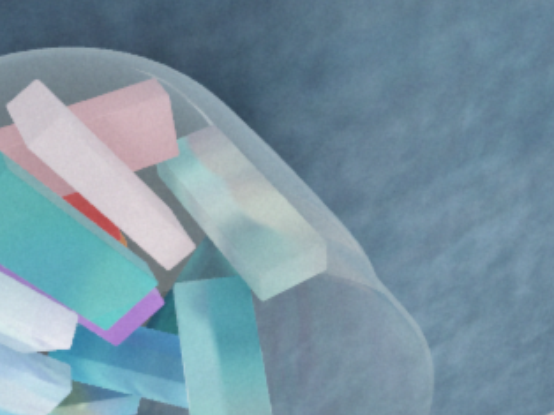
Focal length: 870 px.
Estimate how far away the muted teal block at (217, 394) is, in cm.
16.1
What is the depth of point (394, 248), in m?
0.24
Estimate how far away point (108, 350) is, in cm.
18.8
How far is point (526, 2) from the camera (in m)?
0.21
